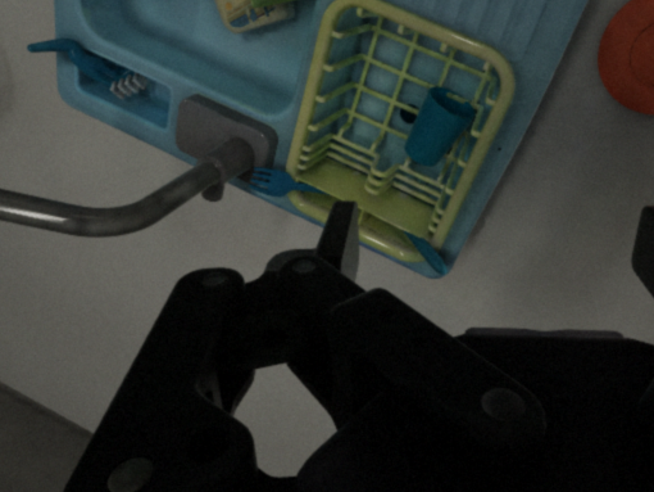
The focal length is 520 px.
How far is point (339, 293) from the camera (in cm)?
10.4
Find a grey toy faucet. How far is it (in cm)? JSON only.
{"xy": [231, 138], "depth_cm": 41.0}
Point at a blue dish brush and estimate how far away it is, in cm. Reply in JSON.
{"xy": [126, 84], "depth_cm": 44.5}
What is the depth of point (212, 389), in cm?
9.3
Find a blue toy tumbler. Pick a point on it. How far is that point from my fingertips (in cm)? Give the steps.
Where the fingertips would meet: pixel (489, 213), depth ≈ 17.1 cm
Blue toy tumbler: pixel (419, 144), depth ≈ 40.4 cm
Forward = object depth - fingertip depth = 40.4 - 17.1 = 23.3 cm
Right of the fingertips ≈ -1.0 cm
Down from the fingertips ≈ -4.8 cm
Distance = √(forward² + right² + down²) = √(23.3² + (-1.0)² + (-4.8)²) = 23.8 cm
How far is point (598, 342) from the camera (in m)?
0.094
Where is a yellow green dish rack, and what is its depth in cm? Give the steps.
Position in the image: (373, 208)
Opposite edges: (305, 88), (479, 167)
Span in pixels = √((479 - 305)² + (167 - 88)²) = 191 px
True span ≈ 14.0 cm
Distance = focal length × true span / span in pixels = 520 × 14.0 / 191 = 38.1 cm
